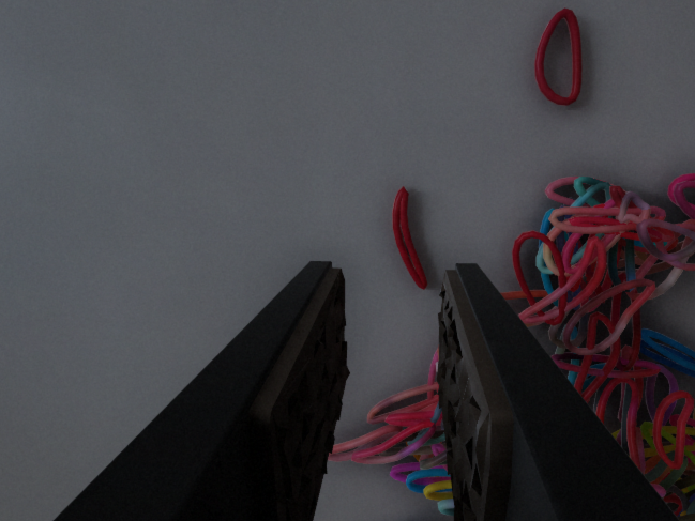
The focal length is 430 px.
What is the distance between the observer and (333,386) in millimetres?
66

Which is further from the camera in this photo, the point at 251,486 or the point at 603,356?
the point at 603,356

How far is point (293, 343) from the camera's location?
1.95 inches

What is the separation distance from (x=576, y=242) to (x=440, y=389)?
0.05m

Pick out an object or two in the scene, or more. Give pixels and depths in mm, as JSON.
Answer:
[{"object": "red rubber band", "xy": [401, 196], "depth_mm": 105}]

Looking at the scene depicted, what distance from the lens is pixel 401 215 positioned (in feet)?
0.35

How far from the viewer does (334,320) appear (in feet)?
0.23

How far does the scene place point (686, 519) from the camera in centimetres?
9.7

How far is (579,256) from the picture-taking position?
0.322 ft

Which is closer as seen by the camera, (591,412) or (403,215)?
(591,412)

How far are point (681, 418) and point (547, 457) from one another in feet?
0.38

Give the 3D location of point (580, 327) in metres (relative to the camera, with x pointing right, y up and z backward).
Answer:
(0.063, -0.018, -0.106)

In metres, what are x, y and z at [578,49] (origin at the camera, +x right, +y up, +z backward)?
(0.052, 0.047, -0.093)

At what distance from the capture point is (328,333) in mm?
64

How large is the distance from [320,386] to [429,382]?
0.225 ft

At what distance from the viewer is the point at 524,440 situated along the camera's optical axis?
3.1 cm

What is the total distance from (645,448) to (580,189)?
80mm

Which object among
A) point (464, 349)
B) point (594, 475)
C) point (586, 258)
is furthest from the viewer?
point (586, 258)
